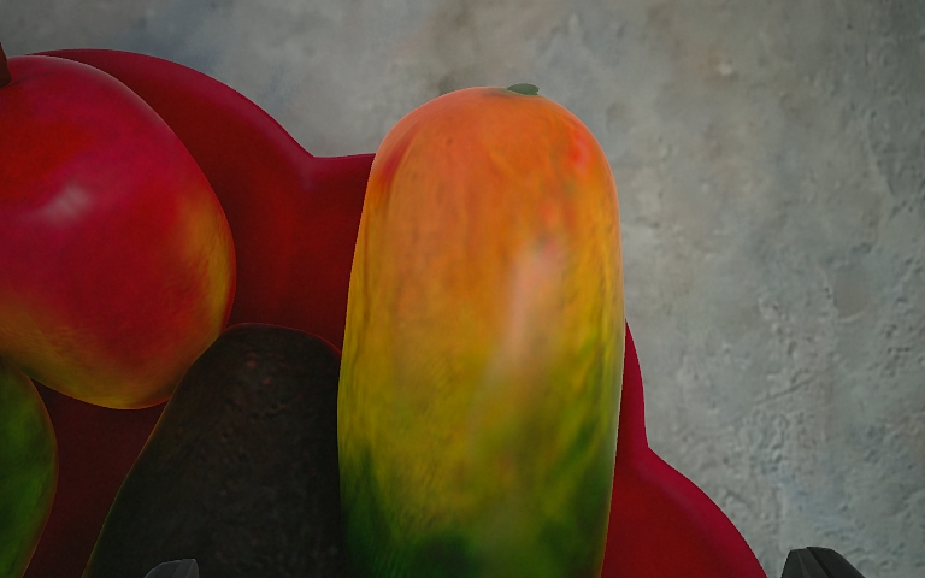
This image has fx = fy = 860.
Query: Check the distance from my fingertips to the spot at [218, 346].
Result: 9.1 cm.
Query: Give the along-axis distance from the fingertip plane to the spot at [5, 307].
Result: 5.3 cm.
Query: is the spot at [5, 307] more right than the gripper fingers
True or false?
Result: False.
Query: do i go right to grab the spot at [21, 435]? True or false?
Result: False.
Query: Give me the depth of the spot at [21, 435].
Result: 15.5 cm.
